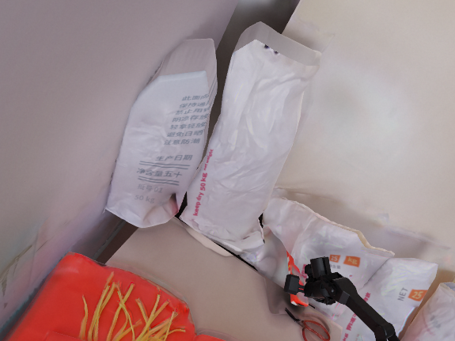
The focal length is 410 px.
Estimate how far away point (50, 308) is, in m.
1.066
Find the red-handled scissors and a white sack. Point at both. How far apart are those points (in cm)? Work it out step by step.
Red-handled scissors: at (307, 327), depth ≈ 141.5 cm
White sack: at (257, 101), depth ≈ 119.5 cm
Offset in the image plane ≈ 75.8 cm
Depth offset = 141.5 - 119.5 = 22.0 cm
Total distance = √(offset in the image plane² + depth offset²) = √(75.8² + 22.0²) = 78.9 cm
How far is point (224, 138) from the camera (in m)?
1.173
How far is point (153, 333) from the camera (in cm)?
114.1
